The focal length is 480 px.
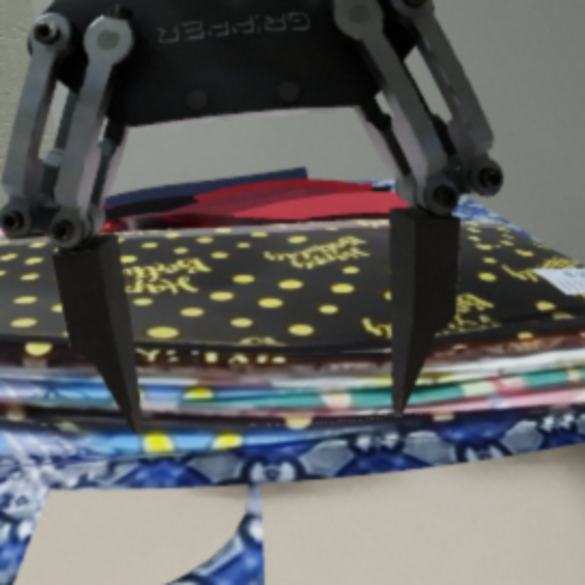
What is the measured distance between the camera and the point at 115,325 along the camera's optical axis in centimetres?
11.7

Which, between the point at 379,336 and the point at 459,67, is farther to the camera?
the point at 379,336

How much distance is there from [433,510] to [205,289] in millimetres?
130

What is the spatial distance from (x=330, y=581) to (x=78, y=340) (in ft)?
0.301

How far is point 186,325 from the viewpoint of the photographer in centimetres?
17.1

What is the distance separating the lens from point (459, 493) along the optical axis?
137mm

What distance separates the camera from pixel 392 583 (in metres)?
0.108

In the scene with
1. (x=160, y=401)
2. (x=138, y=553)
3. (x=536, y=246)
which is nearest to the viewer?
(x=138, y=553)

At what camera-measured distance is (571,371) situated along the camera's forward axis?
0.170m

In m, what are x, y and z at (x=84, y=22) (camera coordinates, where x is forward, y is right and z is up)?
(0.090, -0.042, 0.062)

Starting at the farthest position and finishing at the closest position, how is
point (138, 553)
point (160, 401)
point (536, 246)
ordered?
point (536, 246) > point (160, 401) > point (138, 553)

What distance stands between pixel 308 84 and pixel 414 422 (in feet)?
0.377

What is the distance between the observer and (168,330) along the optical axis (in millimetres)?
167

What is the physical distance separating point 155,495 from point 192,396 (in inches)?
1.44

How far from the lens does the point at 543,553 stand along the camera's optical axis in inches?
4.44

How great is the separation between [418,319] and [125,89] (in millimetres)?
89

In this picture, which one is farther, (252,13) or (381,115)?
(381,115)

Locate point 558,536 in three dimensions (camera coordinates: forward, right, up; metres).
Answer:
(0.118, 0.084, -0.067)

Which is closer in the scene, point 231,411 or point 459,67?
point 459,67

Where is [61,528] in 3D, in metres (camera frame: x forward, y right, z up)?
(0.122, -0.069, -0.072)

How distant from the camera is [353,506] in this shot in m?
0.134

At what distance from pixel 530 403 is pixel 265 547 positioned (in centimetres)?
11.0

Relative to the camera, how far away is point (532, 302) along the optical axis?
18.8 centimetres
